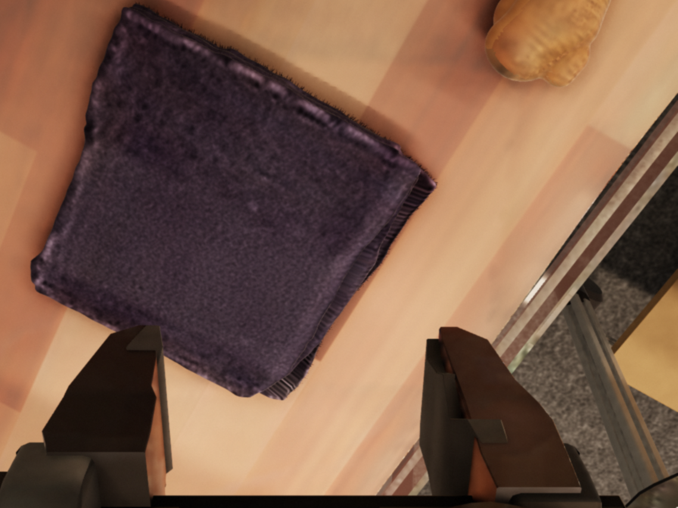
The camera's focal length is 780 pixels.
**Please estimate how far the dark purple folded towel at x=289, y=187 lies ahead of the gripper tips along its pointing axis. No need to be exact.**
about 0.10 m

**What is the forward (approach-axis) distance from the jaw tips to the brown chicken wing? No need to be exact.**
about 0.08 m

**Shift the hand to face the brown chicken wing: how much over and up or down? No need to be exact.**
right 0.06 m / up 0.05 m

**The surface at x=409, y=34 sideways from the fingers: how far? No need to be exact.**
right 0.03 m

